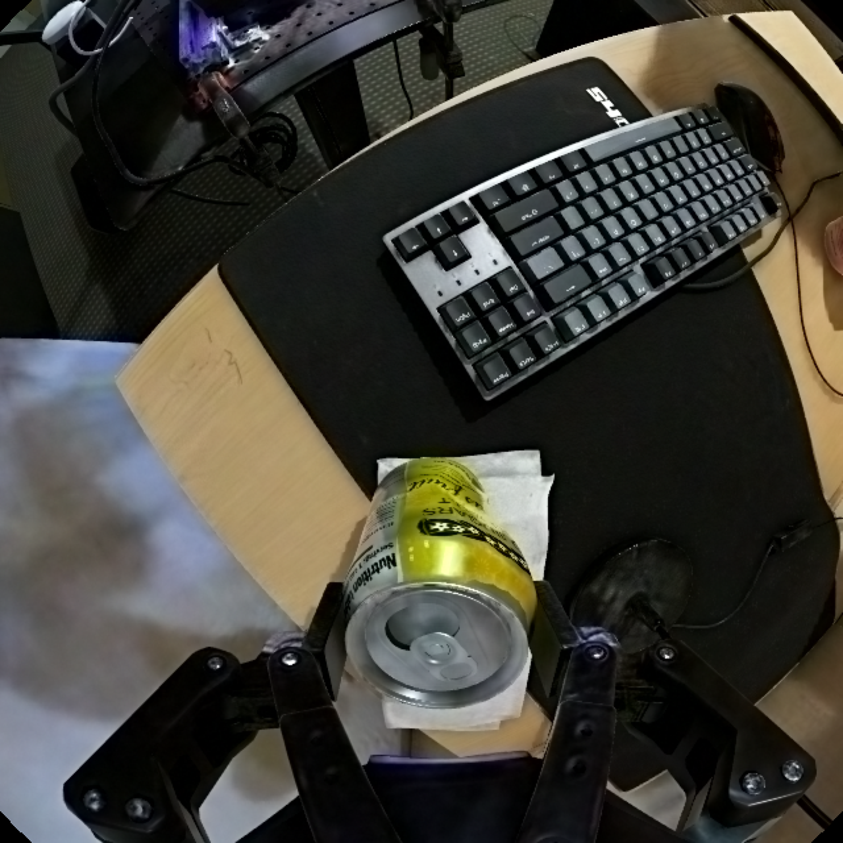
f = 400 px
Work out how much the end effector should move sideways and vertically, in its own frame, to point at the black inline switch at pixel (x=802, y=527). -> Right by 15.8 inches; down by 2.8 inches.
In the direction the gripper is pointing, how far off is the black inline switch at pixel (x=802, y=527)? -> 5.2 inches.
